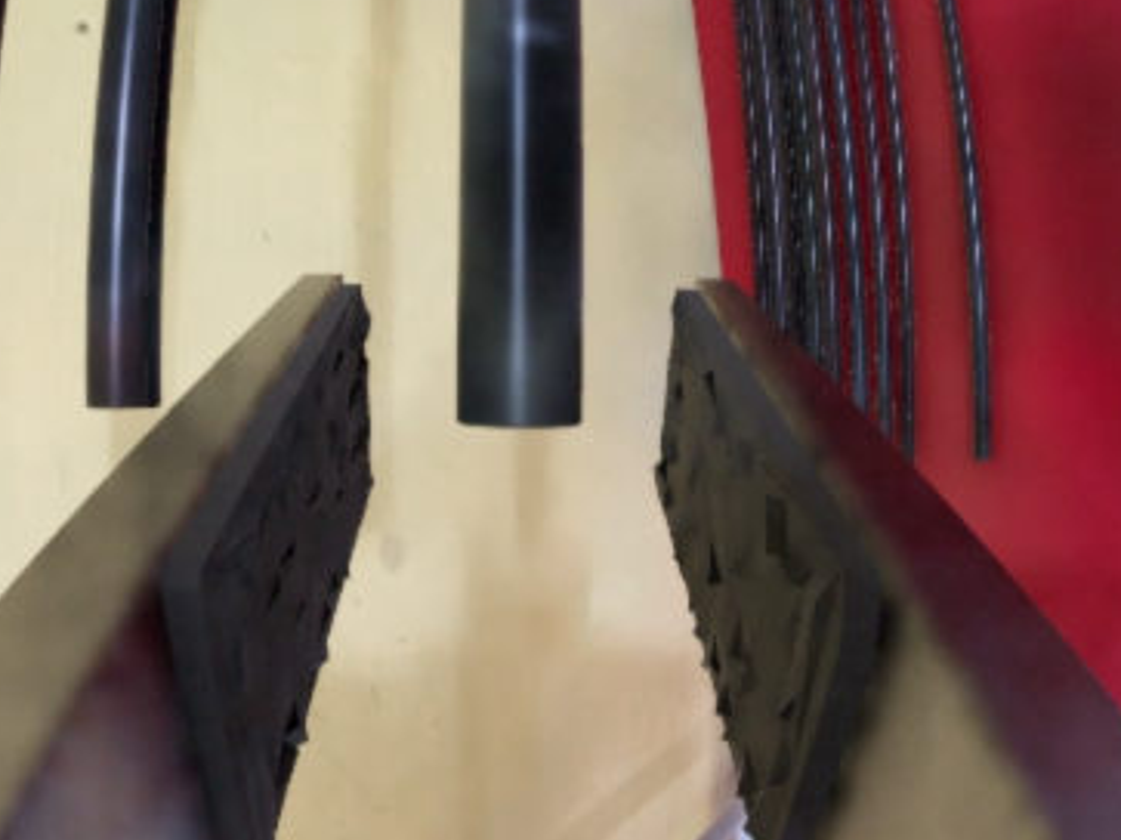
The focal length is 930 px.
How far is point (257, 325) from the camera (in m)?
0.07
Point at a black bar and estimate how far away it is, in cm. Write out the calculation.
Pixel: (523, 375)
Edges: (460, 66), (583, 66)
Span in pixels = 583 - 460 = 123 px
Real span ≈ 1.1 cm
Depth = focal length × real span / span in pixels = 930 × 1.1 / 123 = 8.3 cm
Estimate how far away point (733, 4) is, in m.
0.56
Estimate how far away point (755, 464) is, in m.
0.06
